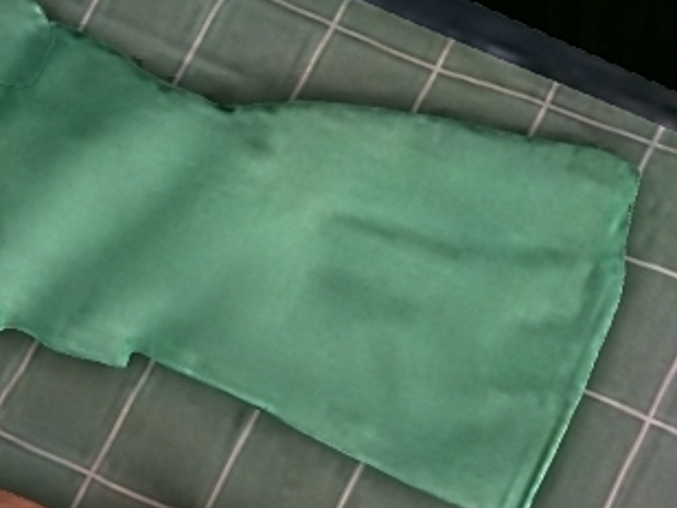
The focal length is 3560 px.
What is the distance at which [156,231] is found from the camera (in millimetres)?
1176

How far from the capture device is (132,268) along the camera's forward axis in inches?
46.10

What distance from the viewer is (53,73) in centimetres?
120.2

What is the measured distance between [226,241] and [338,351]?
0.172 feet

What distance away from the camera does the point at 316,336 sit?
3.818 feet

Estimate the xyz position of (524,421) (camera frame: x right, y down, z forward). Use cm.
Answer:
(6.0, 5.4, 115.2)

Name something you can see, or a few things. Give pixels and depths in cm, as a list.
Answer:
- green rubber glove (338, 318): 116.6 cm

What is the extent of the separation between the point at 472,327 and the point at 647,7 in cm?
50.1

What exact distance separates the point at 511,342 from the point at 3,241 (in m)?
0.171

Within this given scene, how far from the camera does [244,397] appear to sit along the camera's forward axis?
115.9 centimetres

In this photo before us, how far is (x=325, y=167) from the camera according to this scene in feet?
3.878

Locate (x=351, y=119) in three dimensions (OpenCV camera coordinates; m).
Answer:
(0.004, -0.045, 1.189)

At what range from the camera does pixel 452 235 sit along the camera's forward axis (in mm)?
1176

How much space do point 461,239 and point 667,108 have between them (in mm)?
87

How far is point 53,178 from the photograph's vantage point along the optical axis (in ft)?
3.869
